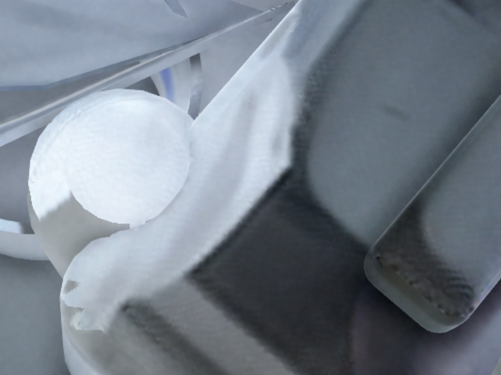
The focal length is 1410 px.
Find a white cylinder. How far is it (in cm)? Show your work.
Location: (107, 138)
Endpoints: (29, 215), (186, 111)
Span in pixels = sqrt((186 - 29)**2 + (215 - 111)**2) = 188 px
True span ~ 4.7 cm
Distance = focal length * true span / span in pixels = 1410 * 4.7 / 188 = 35.2 cm
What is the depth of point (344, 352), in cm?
33.5
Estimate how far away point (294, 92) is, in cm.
35.0
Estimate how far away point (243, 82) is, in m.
0.35
